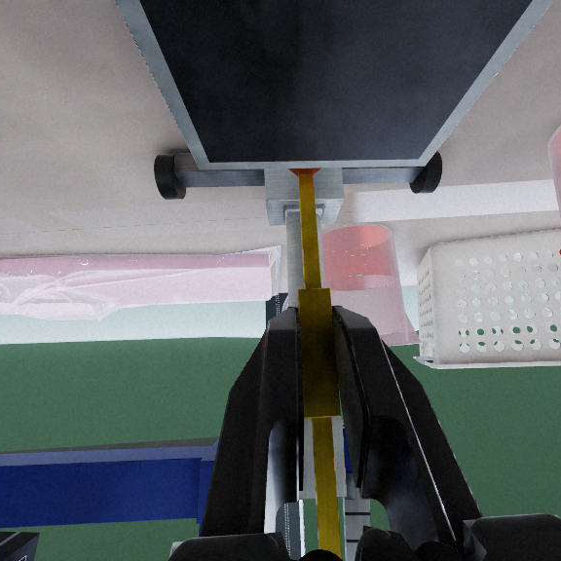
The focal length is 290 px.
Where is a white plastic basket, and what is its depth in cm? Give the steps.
Position in the image: (519, 265)
Endpoints: (541, 231), (545, 366)
Span in the image = √((545 - 541)² + (366 - 231)²) = 135 px
Real span ≈ 14.5 cm
Depth = focal length · real span / span in the image = 290 · 14.5 / 135 = 31.1 cm
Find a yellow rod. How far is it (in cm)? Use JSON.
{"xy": [313, 304], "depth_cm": 9.8}
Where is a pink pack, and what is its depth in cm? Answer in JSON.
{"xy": [211, 277], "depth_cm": 38.8}
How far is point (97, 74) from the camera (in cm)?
11.7
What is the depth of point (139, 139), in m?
0.154
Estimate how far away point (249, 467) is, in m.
0.050
